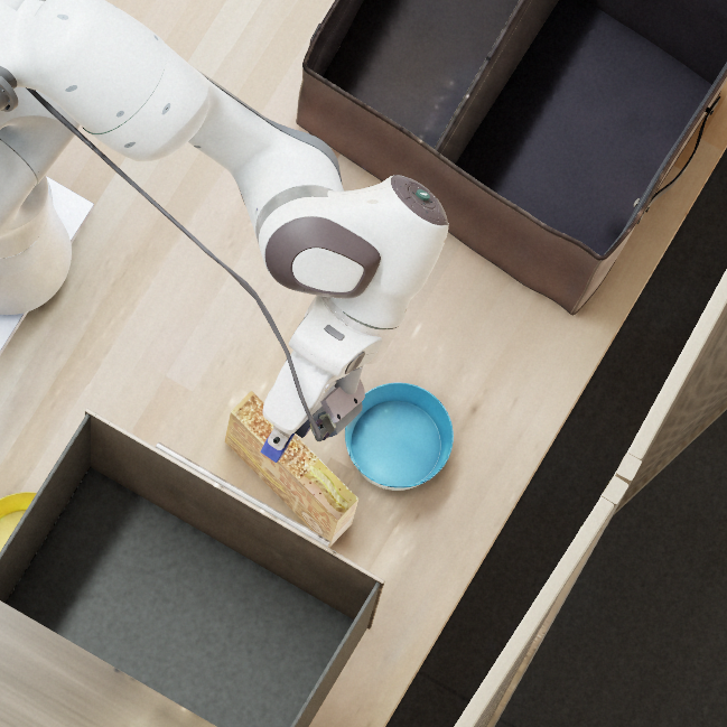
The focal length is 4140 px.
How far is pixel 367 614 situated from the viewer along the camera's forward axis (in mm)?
4054

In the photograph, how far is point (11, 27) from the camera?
380.9cm

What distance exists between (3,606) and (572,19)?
108.8 cm

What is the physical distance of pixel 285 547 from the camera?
4.05 meters

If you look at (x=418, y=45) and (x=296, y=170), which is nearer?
(x=296, y=170)

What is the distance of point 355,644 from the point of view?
4131 mm

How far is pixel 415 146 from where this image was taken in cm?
437.3

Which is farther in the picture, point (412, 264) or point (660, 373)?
point (660, 373)

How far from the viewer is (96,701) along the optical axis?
3907 mm

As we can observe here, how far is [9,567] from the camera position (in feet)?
13.29

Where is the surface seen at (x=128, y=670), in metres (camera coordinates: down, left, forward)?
(0.307, 0.235, 4.139)

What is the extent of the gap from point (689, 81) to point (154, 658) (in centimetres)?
95.6

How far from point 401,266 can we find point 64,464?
38.0 cm

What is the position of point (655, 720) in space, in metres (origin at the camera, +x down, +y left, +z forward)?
(0.451, -0.369, 5.215)

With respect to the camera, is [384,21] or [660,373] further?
[660,373]

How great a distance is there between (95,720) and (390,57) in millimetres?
998

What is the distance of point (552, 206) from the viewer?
4.56 meters
